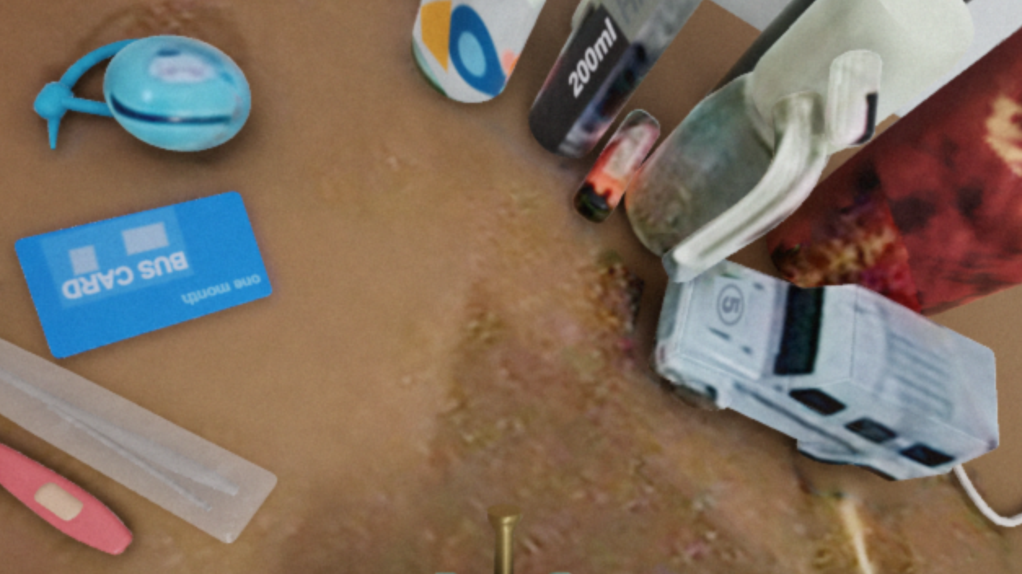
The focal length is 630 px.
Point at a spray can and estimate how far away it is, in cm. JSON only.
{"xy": [638, 25], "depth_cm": 27.9}
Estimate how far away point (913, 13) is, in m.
0.224
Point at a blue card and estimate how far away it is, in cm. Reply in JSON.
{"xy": [160, 289], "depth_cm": 26.8}
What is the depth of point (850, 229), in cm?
34.5
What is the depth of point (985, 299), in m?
0.451
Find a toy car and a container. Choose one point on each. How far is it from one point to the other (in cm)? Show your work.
Toy car: at (760, 346), depth ≈ 30.4 cm
Container: at (797, 106), depth ≈ 22.7 cm
Difference across the image ≈ 9.2 cm
Depth difference = 30.4 - 22.7 = 7.7 cm
Total distance = sqrt(difference across the image^2 + depth difference^2) = sqrt(9.2^2 + 7.7^2) = 12.0 cm
